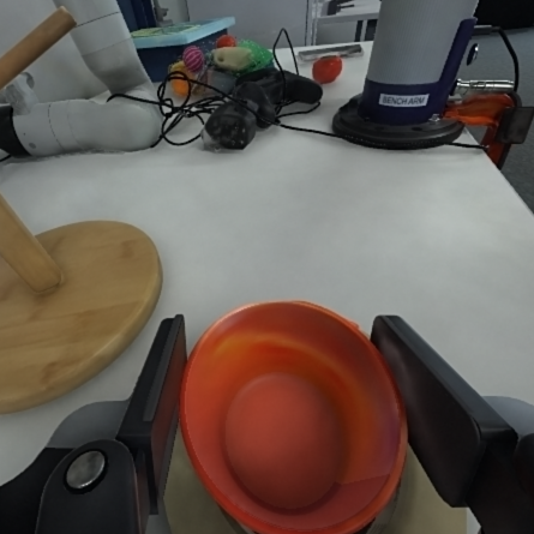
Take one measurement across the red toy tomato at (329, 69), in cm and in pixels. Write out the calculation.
Physical size ≈ 5.8 cm
Edges: (312, 69), (342, 69)
Apparent size = 342 − 312 = 30 px
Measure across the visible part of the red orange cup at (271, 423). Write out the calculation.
Physical size ≈ 5.5 cm
Edges: (180, 423), (406, 423)
Apparent size = 406 − 180 = 226 px
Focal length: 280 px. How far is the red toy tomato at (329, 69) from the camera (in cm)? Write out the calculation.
Depth = focal length × physical size / apparent size = 280 × 5.8 / 30 = 54.1 cm
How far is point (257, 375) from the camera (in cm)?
11.8
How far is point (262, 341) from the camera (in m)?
0.107
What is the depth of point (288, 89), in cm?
46.5
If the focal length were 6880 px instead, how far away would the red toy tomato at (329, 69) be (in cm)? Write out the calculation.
Depth = focal length × physical size / apparent size = 6880 × 5.8 / 30 = 1330.1 cm
